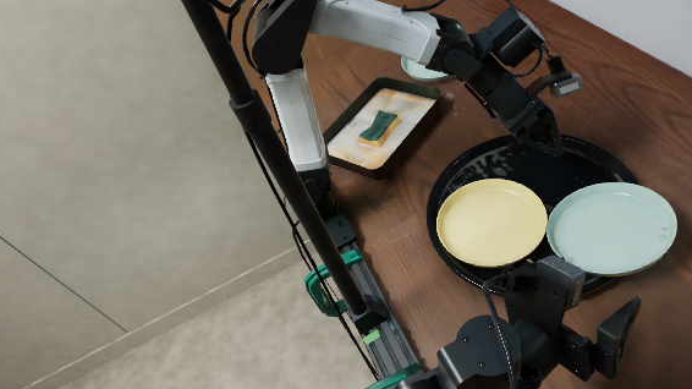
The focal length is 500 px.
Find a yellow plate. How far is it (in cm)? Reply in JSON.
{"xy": [503, 218], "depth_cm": 87.1}
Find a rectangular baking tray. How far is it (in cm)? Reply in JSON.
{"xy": [418, 103], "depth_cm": 113.6}
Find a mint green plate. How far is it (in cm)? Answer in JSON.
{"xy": [602, 244], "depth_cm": 77.6}
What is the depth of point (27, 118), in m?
1.194
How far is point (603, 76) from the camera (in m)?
1.065
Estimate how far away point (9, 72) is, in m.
1.122
